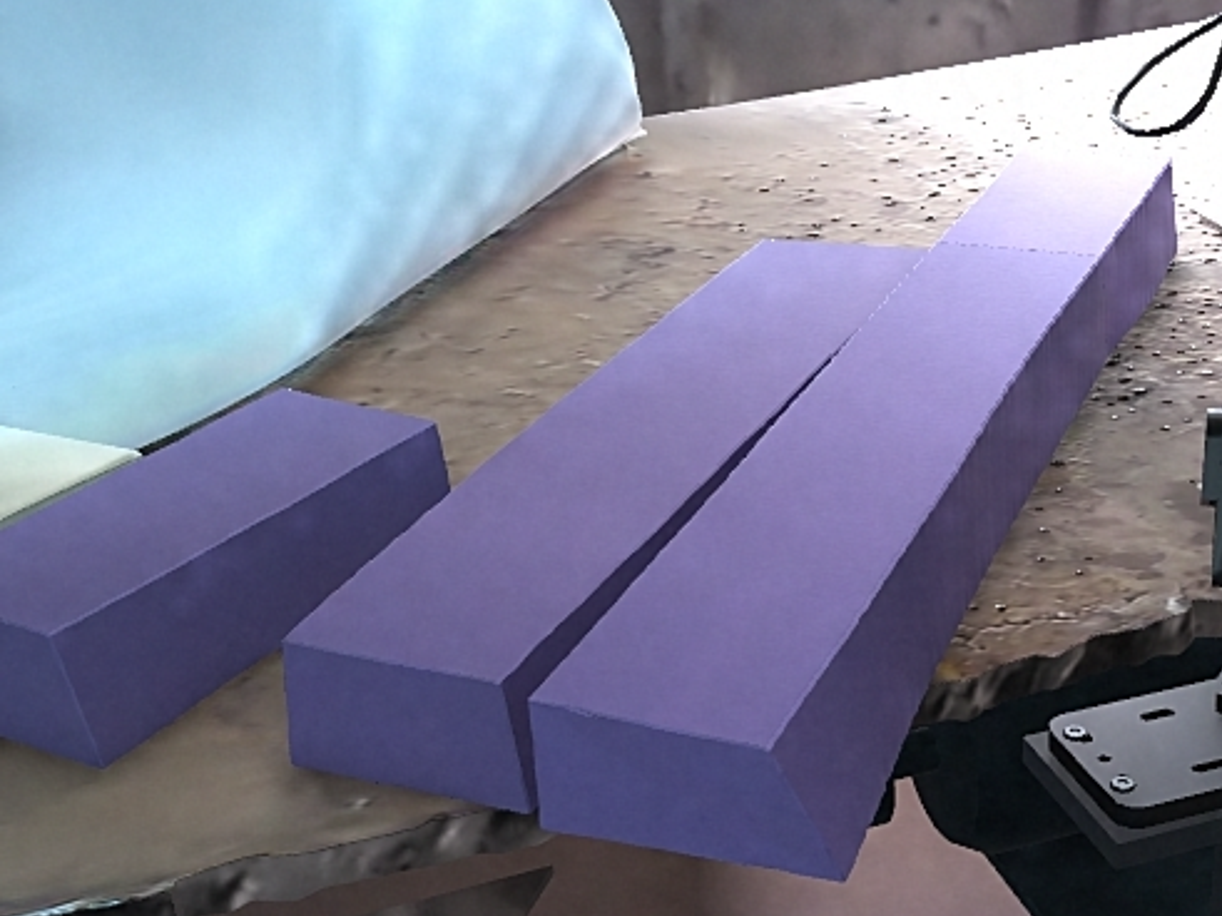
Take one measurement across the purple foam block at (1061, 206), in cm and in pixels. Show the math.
True span ≈ 12.4 cm
Edge pixels: (1003, 168), (1164, 273)
Span in the image = sqrt((1164 - 1003)^2 + (273 - 168)^2) = 192 px
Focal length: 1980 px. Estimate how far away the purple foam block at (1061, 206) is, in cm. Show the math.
Depth = focal length * true span / span in the image = 1980 * 12.4 / 192 = 127.9 cm
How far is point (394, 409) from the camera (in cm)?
112.3
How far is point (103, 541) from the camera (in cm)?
86.0
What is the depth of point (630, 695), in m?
0.740
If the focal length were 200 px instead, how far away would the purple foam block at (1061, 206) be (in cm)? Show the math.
Depth = focal length * true span / span in the image = 200 * 12.4 / 192 = 12.9 cm
